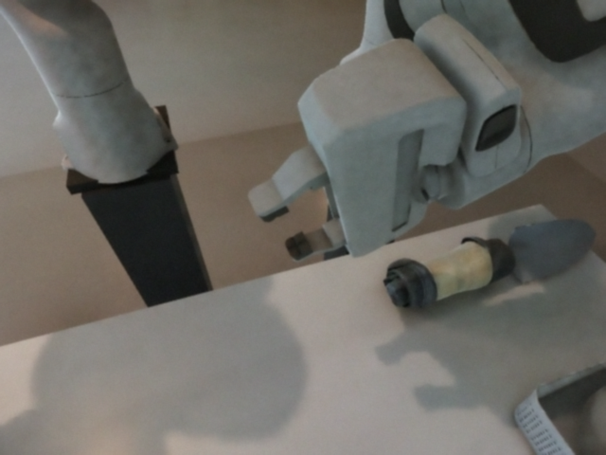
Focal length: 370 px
Query: Say the depth of the shovel at (489, 260). Give it in cm. Just the number.
Result: 44.4
Query: i need the depth for the point at (132, 196)
Give it in cm. Just the number.
Result: 62.1
Query: Calculate the distance from the point at (132, 196) to the shovel at (489, 260). Give it in cm. Just the number.
Result: 55.1
